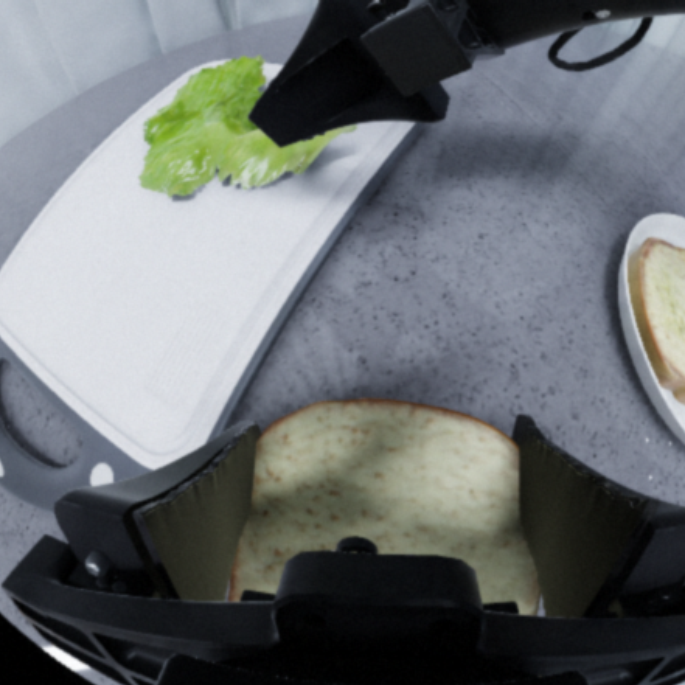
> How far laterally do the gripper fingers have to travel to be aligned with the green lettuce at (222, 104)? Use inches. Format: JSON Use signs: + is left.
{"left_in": 4.5}
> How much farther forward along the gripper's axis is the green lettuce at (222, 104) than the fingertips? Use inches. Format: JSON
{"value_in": 5.1}
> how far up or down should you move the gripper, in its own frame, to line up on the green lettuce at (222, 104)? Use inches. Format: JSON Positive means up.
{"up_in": 6.9}
